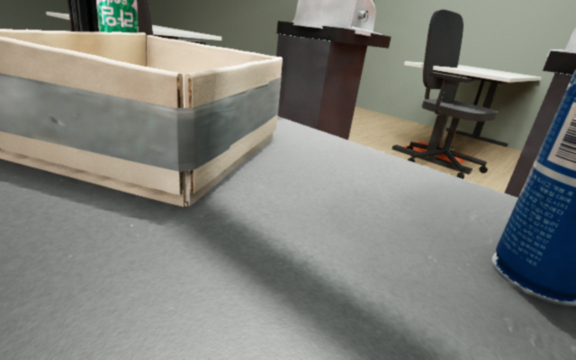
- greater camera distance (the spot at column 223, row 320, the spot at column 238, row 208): the spot at column 238, row 208
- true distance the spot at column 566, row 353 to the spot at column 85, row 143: 312 millimeters
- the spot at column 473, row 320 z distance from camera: 175 millimeters
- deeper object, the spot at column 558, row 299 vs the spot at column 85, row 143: the spot at column 85, row 143
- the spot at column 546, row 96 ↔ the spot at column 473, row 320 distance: 410 millimeters
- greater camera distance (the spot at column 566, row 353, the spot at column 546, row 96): the spot at column 546, row 96
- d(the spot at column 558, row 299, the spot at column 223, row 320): 191 millimeters
